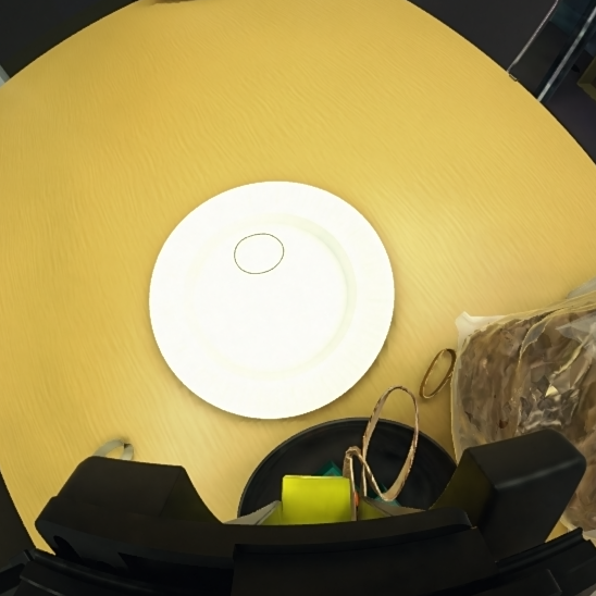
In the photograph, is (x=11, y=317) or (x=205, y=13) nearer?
(x=11, y=317)

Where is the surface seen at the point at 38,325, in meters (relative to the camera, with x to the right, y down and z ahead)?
(-0.307, 0.033, 0.321)

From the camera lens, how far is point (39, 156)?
39.6 centimetres

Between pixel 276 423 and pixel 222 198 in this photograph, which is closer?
pixel 276 423

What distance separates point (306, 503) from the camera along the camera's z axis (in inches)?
5.28

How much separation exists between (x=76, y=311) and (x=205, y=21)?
1.795 ft

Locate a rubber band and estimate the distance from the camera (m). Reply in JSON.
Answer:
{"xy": [367, 436], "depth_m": 0.143}

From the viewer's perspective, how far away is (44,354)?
312 mm

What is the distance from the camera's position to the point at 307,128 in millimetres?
374

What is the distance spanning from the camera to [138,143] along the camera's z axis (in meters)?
0.383

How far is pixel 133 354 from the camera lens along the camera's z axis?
309 millimetres

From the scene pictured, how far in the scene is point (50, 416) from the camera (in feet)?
0.961

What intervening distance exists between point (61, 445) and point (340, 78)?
22.43 inches

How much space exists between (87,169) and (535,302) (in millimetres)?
575

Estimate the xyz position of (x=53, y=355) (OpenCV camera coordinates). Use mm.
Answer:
(-274, 64, 311)

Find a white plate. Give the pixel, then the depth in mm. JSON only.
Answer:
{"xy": [307, 307], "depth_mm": 314}

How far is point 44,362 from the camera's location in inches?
12.17

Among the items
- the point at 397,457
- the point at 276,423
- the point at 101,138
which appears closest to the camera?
the point at 397,457

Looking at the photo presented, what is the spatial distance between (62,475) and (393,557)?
15.72 inches
